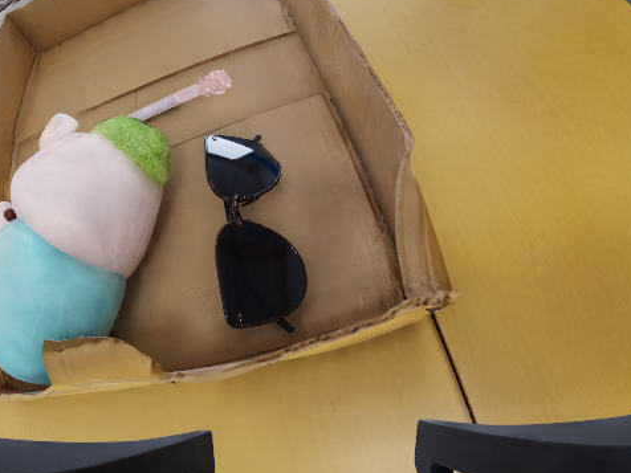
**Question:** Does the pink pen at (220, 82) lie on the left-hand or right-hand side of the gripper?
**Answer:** Left

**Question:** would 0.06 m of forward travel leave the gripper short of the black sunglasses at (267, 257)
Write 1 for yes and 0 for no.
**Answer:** 1

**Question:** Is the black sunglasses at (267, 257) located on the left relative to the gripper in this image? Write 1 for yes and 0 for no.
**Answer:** 1

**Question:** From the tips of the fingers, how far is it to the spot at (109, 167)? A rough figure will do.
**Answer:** Approximately 0.19 m

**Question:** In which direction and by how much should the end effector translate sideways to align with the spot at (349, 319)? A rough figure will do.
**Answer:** Right by 0.02 m

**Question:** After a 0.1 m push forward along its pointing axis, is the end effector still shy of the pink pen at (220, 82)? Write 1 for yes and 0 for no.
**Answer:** 1

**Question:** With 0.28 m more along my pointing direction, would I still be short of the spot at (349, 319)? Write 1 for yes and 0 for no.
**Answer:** 0

